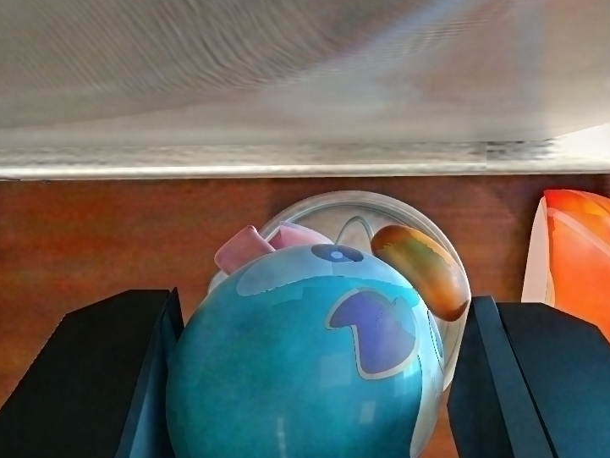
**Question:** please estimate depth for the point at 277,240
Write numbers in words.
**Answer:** One hundred thirty-five millimetres

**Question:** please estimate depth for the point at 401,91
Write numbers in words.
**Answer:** One hundred five millimetres

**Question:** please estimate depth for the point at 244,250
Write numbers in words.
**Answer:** One hundred nineteen millimetres

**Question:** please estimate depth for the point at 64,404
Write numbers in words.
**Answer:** Seventy-two millimetres

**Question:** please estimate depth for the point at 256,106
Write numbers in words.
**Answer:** One hundred nineteen millimetres

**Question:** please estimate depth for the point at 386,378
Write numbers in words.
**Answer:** Seventy-three millimetres

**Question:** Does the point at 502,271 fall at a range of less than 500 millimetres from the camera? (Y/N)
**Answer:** Y

